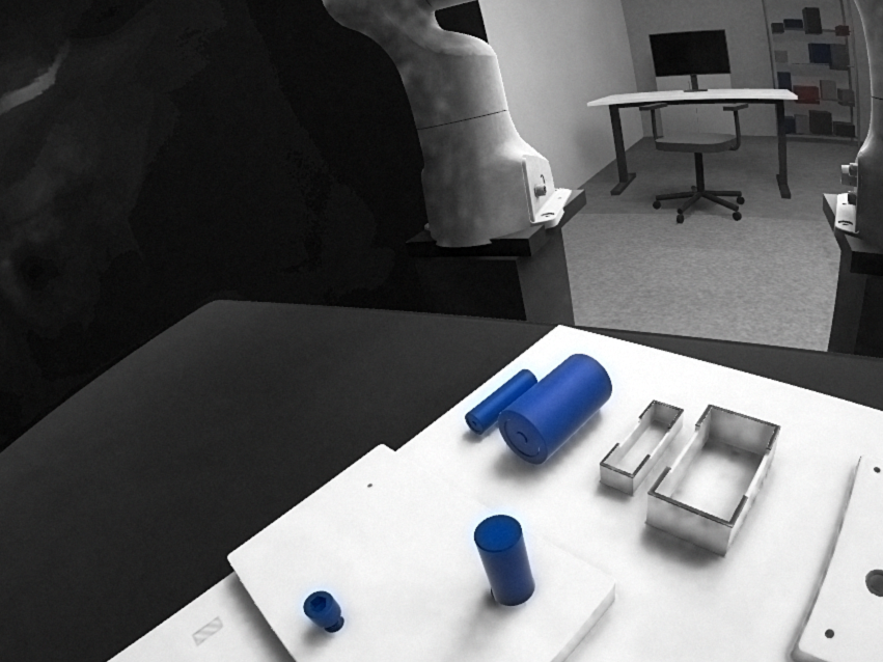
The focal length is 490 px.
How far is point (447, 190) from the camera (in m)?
0.528
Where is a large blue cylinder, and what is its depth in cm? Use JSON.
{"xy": [552, 401], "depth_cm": 23.5}
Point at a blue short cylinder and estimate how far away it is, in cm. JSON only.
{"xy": [496, 533], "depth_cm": 15.2}
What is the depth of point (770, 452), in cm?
18.6
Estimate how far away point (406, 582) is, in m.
0.181
